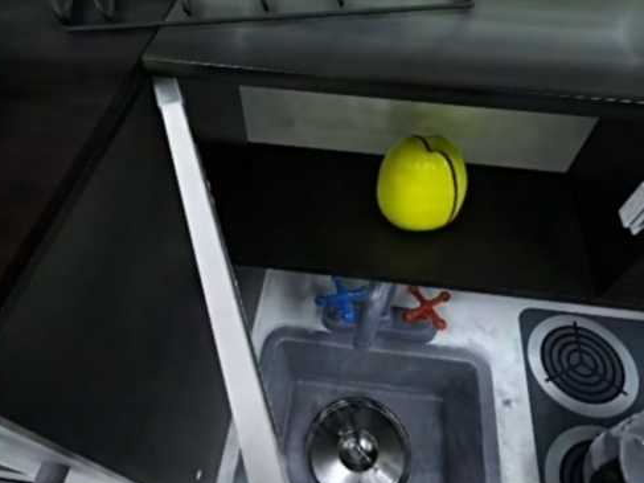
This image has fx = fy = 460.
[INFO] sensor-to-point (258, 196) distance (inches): 14.8
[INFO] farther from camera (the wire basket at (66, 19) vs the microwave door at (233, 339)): wire basket
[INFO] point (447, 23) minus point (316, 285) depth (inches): -13.2
